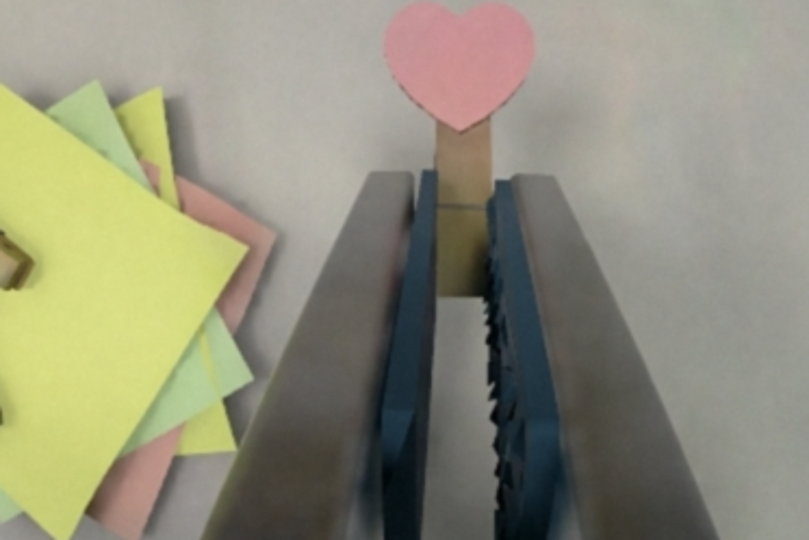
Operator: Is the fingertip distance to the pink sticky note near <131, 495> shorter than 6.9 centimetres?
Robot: no
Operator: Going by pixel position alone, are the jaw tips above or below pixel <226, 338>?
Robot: above
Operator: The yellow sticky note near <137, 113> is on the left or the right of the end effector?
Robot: left
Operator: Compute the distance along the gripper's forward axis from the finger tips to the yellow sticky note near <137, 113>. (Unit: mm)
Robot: 55 millimetres
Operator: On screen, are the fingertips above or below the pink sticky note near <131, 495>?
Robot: above
